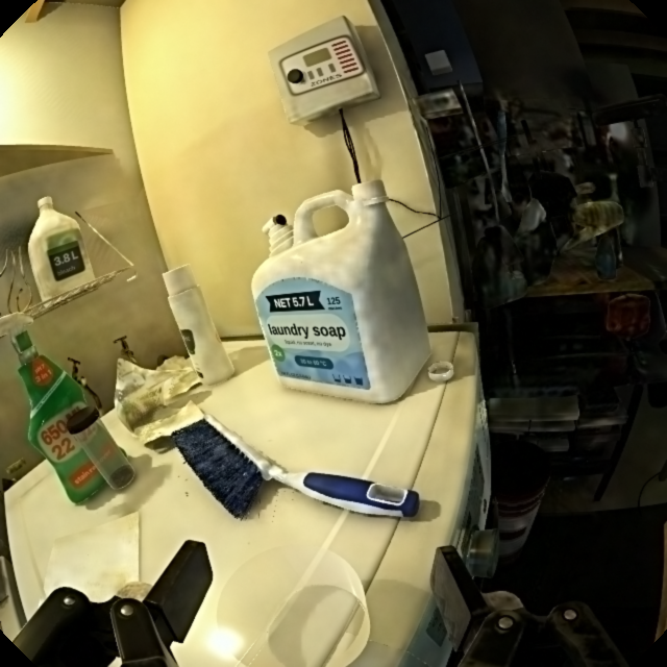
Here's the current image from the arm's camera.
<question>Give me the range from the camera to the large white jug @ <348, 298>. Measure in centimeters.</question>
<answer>around 32.4 centimetres</answer>
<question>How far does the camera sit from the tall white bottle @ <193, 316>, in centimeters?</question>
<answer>around 51.4 centimetres</answer>
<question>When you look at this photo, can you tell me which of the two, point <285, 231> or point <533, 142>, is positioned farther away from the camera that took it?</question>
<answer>point <533, 142></answer>
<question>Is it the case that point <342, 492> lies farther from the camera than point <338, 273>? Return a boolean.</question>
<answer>false</answer>
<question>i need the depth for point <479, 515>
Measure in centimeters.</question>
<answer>around 26.0 centimetres</answer>
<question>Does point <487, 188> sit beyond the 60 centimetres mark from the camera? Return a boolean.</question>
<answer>true</answer>
